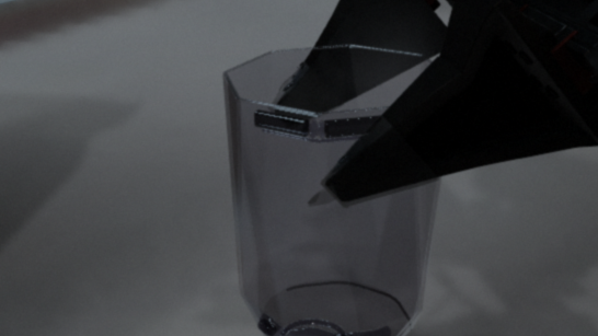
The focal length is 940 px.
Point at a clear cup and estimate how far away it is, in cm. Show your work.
Position in the image: (363, 288)
Edges: (233, 212), (438, 196)
Size in the image = sqrt((438 - 233)^2 + (212 - 196)^2) = 206 px
Real size: about 7.3 cm
Depth = focal length * real size / size in the image = 940 * 7.3 / 206 = 33.3 cm
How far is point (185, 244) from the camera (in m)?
0.451
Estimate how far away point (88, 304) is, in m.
0.403
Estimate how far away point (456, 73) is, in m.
0.278
